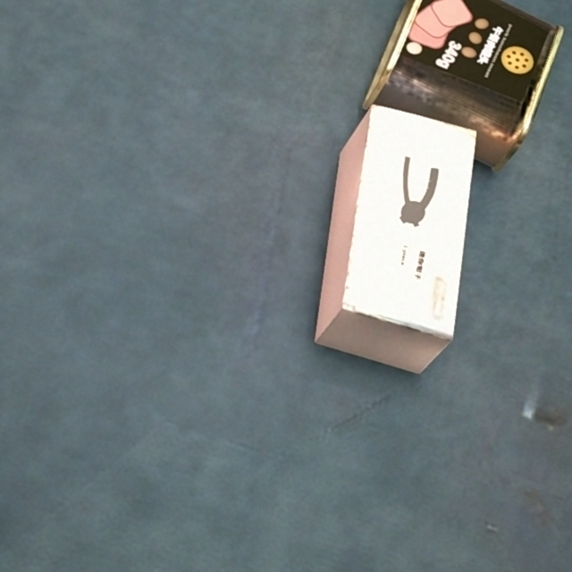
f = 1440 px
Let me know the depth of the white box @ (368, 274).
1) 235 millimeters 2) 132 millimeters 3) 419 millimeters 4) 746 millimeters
4
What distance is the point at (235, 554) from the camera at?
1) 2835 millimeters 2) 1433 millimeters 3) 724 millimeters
3
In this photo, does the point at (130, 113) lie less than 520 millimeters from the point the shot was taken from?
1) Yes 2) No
2
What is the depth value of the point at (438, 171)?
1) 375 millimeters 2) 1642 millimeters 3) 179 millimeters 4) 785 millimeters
4
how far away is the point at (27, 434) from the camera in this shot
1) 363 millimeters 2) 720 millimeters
2
